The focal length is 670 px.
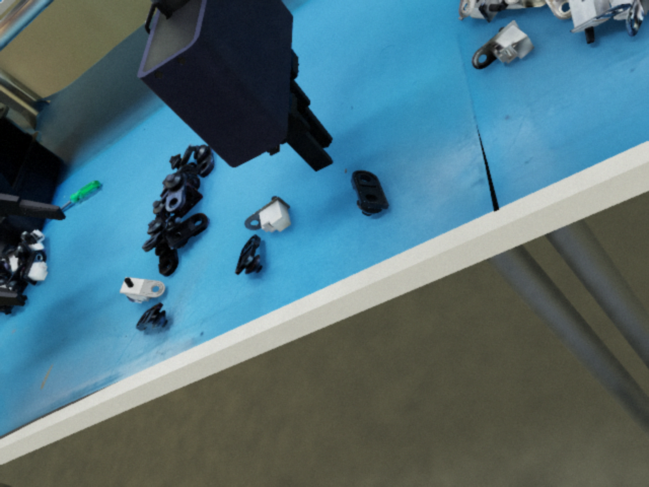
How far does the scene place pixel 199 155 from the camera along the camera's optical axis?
0.688 metres

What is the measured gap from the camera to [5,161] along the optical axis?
0.890 meters

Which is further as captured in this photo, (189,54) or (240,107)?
(240,107)

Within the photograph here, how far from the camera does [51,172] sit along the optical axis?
940 mm

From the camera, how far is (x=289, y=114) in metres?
0.441

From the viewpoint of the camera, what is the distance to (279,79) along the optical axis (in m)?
0.434

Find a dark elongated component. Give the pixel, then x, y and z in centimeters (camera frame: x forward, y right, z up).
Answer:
(174, 192), at (64.5, -14.5, 5.0)

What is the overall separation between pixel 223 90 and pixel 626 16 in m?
0.257

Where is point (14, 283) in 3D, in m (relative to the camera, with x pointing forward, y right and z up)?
(0.805, -0.374, -0.048)

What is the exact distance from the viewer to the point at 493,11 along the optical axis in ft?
1.672

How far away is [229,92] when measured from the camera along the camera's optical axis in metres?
0.382

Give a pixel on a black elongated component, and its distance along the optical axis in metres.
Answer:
(373, 204), 0.466 metres

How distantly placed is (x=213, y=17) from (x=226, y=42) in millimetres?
15

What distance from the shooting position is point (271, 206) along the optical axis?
1.788 ft

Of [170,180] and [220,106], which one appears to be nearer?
[220,106]

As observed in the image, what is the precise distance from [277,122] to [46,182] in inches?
24.79

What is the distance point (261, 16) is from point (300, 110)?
0.251 ft

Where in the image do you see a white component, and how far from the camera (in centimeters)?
(135, 286), 60.6 centimeters

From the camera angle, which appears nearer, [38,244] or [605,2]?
[605,2]

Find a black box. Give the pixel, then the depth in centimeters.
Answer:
(40, 171), 92.2 centimeters

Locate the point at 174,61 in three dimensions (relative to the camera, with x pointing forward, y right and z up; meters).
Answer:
(0.366, -0.082, 0.100)
